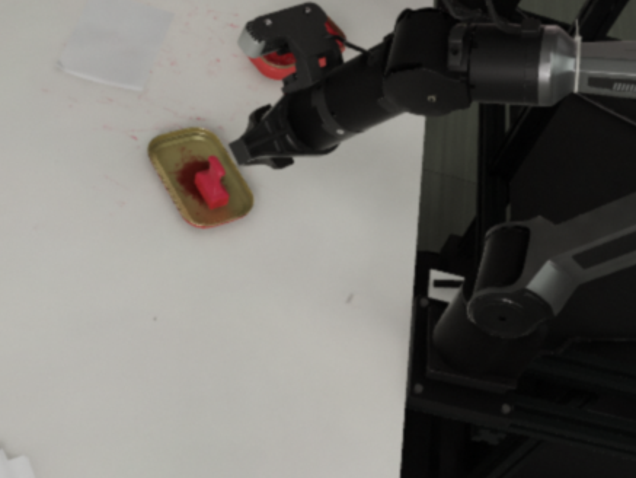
the tin lid at pixel <185, 145>–the paper at pixel <114, 59> distance (centimeters): 15.3
the red stamp at pixel <216, 197>–the spot at <520, 370> distance (centimeters): 36.8
the spot at <227, 22>–the spot at <374, 268> distance (centimeters): 40.6
the spot at <438, 324>–the spot at <291, 254> distance (centimeters): 18.1
the spot at <35, 472>–the spot at <300, 439> distance (centimeters): 23.5
the paper at pixel <114, 59> rearward offset from the spot at <300, 439> (centimeters): 22.5
nearest to cam (the spot at <35, 472>|the tin lid at pixel <185, 145>): spot at <35, 472>
